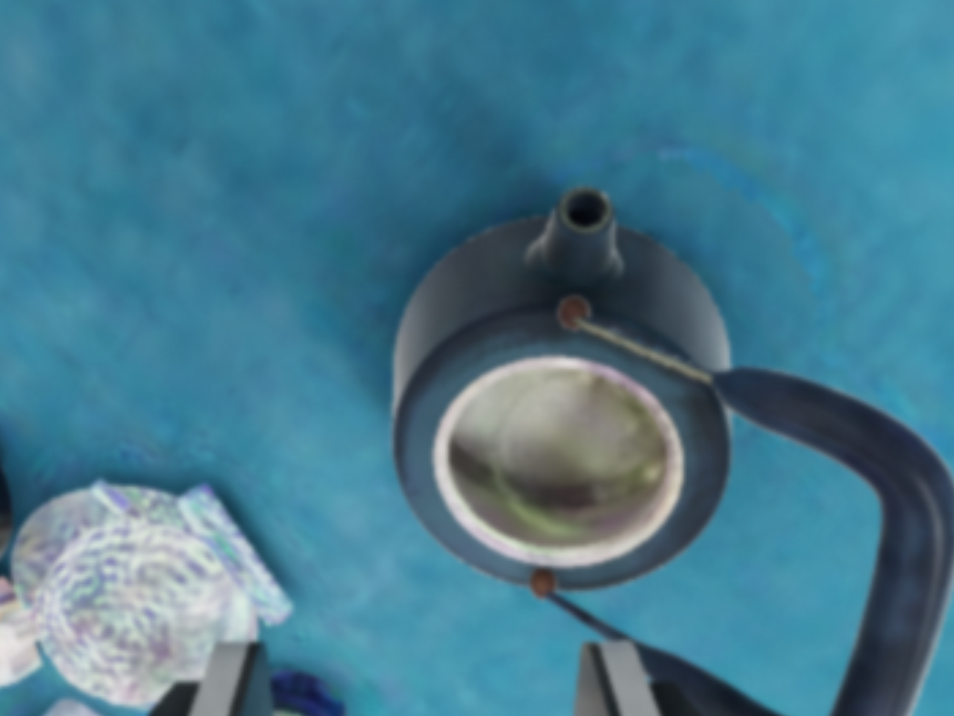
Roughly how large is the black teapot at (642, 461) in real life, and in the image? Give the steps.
Physical size: about 13.2 cm
Edges: (417, 289), (925, 677)
Apparent size = sqrt((925 - 417)^2 + (677 - 289)^2) = 639 px
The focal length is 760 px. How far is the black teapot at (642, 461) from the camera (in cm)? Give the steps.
Distance = focal length * physical size / apparent size = 760 * 13.2 / 639 = 15.7 cm
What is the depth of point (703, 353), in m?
0.179
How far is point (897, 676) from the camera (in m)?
0.127
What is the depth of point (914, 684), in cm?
12.8
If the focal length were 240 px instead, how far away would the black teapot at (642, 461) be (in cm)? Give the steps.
Distance = focal length * physical size / apparent size = 240 * 13.2 / 639 = 5.0 cm
